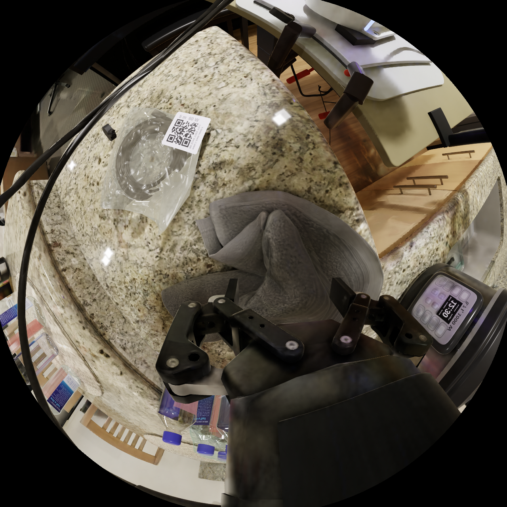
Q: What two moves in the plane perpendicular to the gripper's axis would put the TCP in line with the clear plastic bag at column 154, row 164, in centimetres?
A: left: 16.6; up: 13.4
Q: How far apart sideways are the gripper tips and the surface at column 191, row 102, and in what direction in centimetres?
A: left: 12.2
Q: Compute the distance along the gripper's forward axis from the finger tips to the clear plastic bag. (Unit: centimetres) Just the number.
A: 7.0
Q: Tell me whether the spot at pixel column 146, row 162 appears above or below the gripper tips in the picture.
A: above
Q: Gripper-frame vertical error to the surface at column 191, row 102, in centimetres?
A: up: 23.4
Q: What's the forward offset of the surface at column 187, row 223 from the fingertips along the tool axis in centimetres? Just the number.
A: 8.6
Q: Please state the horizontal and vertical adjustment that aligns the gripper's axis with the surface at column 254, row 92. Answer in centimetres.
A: left: 2.9; up: 24.3
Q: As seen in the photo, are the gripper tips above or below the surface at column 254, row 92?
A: below
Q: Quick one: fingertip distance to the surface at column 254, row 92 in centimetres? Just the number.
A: 25.9
